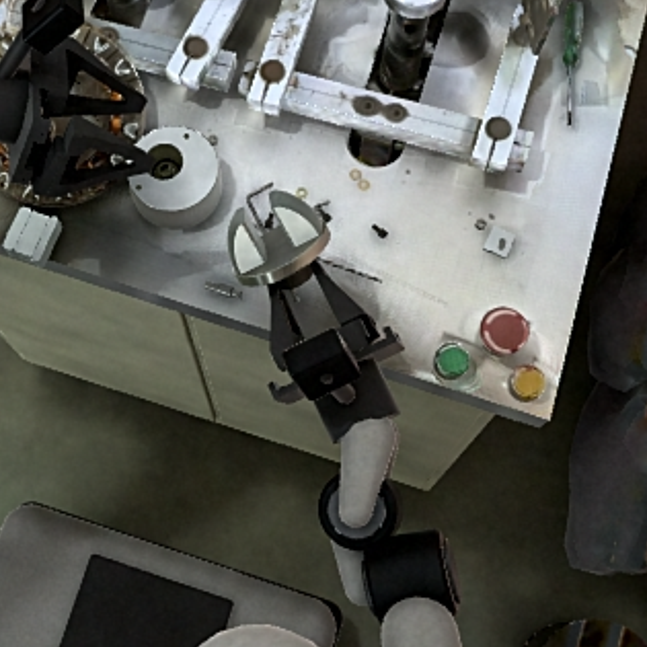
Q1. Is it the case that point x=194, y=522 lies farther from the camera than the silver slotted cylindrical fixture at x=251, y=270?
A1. Yes.

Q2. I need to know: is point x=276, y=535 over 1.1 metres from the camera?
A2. Yes.

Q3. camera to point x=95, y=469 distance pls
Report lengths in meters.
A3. The distance from the camera to point x=95, y=469 is 1.78 metres.

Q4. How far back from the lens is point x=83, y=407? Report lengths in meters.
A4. The distance between the camera and point x=83, y=407 comes out to 1.81 metres.

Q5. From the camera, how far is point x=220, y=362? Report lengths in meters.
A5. The camera is separated from point x=220, y=362 by 1.31 metres.

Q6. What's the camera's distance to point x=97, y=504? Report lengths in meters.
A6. The camera sees point x=97, y=504 at a depth of 1.77 metres.

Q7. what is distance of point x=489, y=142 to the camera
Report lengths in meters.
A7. The distance between the camera and point x=489, y=142 comes out to 1.00 metres.

